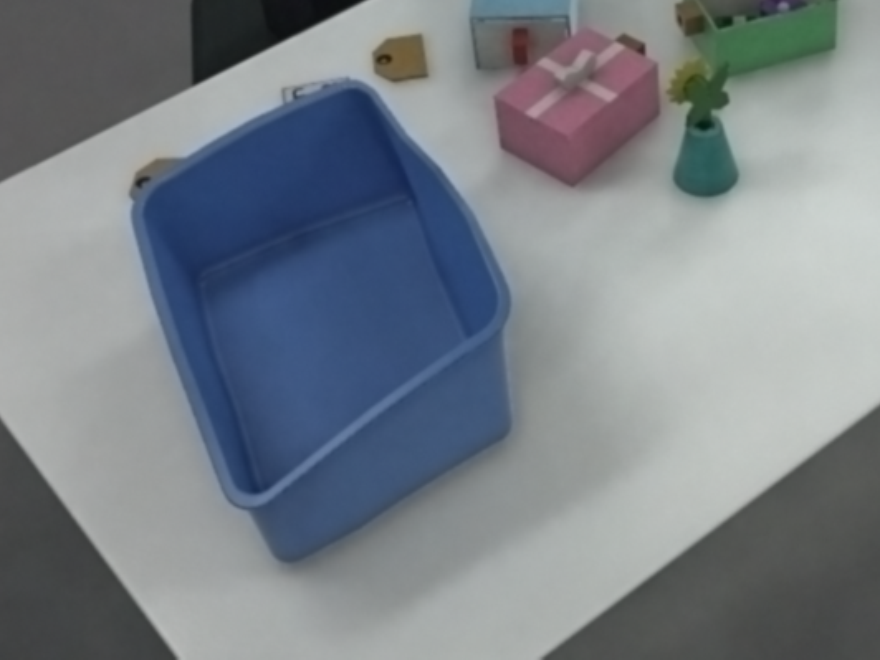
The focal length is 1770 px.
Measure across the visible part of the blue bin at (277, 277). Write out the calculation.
Actual size ≈ 20.5 cm
Opposite edges: (183, 386), (484, 235)
Size in pixels = √((484 − 183)² + (386 − 235)²) = 337 px
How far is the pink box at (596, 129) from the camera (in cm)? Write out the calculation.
Actual size ≈ 12.0 cm
Opposite edges: (503, 149), (654, 118)
Size in pixels = √((654 − 503)² + (149 − 118)²) = 154 px
Depth = focal length × actual size ÷ size in pixels = 1770 × 12.0 ÷ 154 = 137.9 cm
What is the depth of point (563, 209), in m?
1.305
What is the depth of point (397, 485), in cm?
109.5
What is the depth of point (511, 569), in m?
1.073
